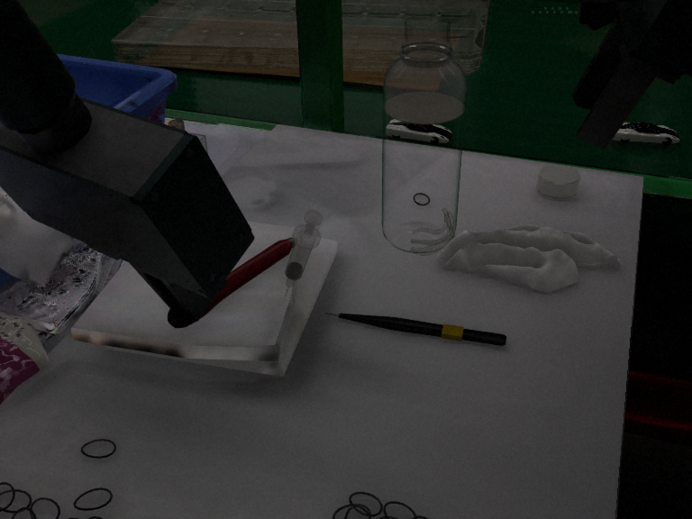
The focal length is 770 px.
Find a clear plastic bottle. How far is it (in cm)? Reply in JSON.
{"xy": [409, 93], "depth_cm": 55.6}
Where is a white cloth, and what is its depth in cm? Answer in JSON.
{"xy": [512, 262], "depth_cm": 60.8}
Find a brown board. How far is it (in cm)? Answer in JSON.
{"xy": [274, 72], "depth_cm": 104.4}
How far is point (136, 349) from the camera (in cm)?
51.7
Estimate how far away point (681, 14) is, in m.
0.47
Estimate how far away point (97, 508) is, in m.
0.43
